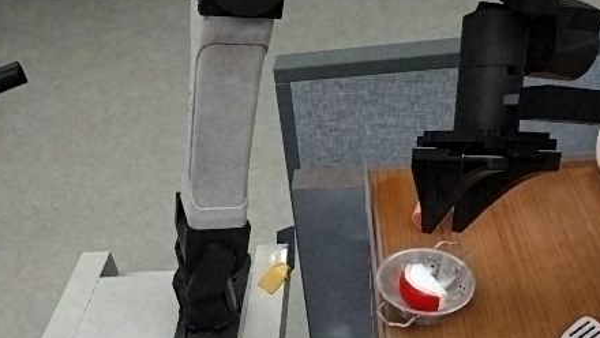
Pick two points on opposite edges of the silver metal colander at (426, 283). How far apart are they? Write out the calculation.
True span ≈ 9.8 cm
Endpoints: (379, 291), (474, 276)
Span in pixels = √((474 - 379)² + (291 - 276)²) = 96 px
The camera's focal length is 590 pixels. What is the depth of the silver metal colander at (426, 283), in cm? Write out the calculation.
Depth = focal length × true span / span in pixels = 590 × 9.8 / 96 = 60.2 cm
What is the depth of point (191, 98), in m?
0.495
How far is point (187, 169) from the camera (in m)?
0.536
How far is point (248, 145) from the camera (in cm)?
51.4
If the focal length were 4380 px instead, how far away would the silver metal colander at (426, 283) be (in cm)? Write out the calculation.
Depth = focal length × true span / span in pixels = 4380 × 9.8 / 96 = 447.1 cm
